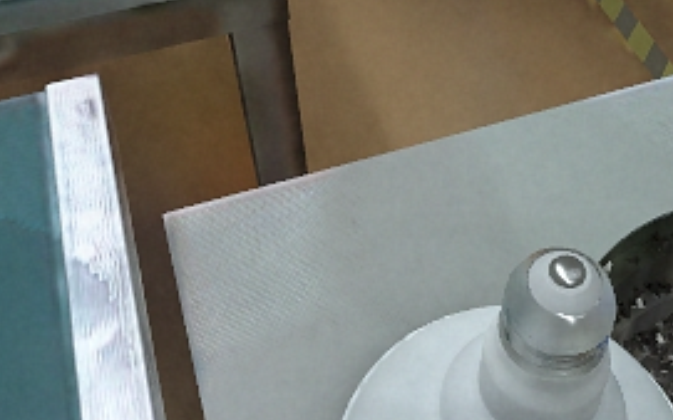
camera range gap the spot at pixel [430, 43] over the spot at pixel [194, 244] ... 42.9 in.
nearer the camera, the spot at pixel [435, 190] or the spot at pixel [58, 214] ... The spot at pixel [58, 214].
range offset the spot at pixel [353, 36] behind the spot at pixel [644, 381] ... 47.1 in.
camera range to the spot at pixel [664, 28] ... 56.7 in.
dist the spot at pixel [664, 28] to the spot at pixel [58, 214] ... 53.1 in.
